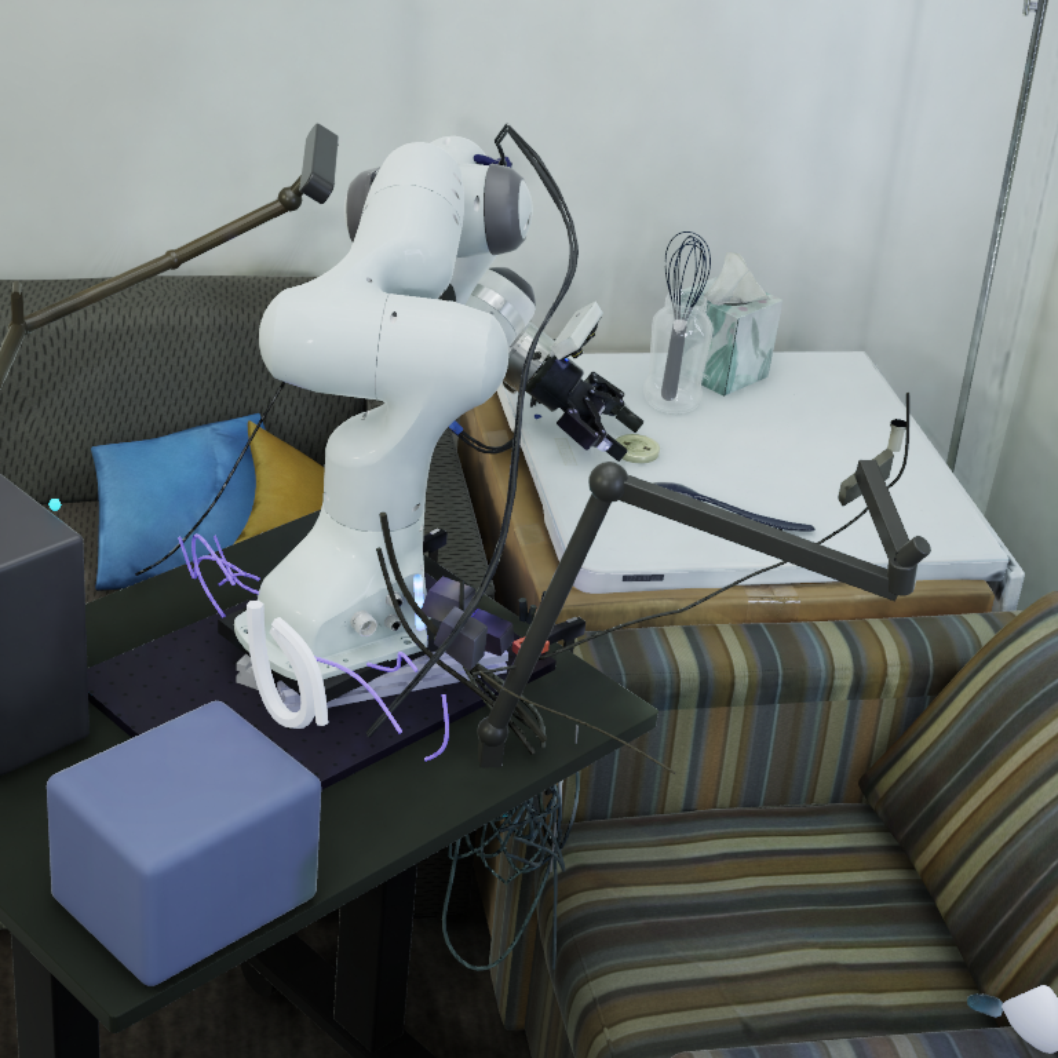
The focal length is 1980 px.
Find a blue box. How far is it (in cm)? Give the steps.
Pixel: (143, 858)
Edge pixels: (60, 904), (305, 767)
Size in the image = sqrt((305 - 60)**2 + (904 - 767)**2) = 281 px
Physical size ~ 26.2 cm
Distance from the camera = focal length * physical size / size in the image = 1980 * 26.2 / 281 = 184.6 cm
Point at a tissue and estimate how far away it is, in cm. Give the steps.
Pixel: (732, 288)
Edge pixels: (709, 301), (752, 273)
Size in the image = sqrt((752 - 709)**2 + (301 - 273)**2) = 51 px
Physical size ~ 7.4 cm
Distance from the camera = focal length * physical size / size in the image = 1980 * 7.4 / 51 = 287.3 cm
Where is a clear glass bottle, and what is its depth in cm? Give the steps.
Pixel: (679, 354)
Edge pixels: (650, 346), (706, 356)
Size in the image = sqrt((706 - 650)**2 + (356 - 346)**2) = 57 px
Physical size ~ 8.3 cm
Distance from the camera = focal length * physical size / size in the image = 1980 * 8.3 / 57 = 288.3 cm
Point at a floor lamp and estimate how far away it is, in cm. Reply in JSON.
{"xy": [960, 413], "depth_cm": 308.3}
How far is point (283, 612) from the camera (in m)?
2.114
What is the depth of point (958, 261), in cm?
334.4
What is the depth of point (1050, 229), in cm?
334.4
